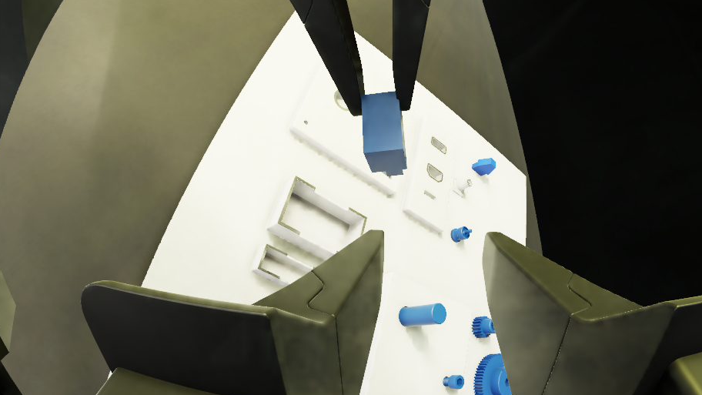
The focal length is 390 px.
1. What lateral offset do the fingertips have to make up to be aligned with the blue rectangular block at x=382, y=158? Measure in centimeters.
Left by 1.6 cm.
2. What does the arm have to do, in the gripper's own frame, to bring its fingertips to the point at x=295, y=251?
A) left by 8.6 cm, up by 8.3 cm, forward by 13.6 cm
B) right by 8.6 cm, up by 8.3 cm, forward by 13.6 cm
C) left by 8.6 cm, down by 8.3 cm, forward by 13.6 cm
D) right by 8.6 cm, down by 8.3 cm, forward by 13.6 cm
C
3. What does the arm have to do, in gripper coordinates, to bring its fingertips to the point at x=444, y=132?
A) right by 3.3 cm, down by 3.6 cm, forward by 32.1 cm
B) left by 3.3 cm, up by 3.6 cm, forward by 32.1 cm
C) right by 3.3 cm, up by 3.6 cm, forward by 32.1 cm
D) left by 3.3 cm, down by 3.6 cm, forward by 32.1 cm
A
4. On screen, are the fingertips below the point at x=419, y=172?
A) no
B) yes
B
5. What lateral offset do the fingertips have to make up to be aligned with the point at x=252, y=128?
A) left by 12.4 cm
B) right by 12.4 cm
A
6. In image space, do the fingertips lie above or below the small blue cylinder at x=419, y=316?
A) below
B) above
B
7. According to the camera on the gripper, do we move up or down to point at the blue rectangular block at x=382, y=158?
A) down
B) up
B
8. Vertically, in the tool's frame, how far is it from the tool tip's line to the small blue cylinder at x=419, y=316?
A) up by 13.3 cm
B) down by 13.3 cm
B
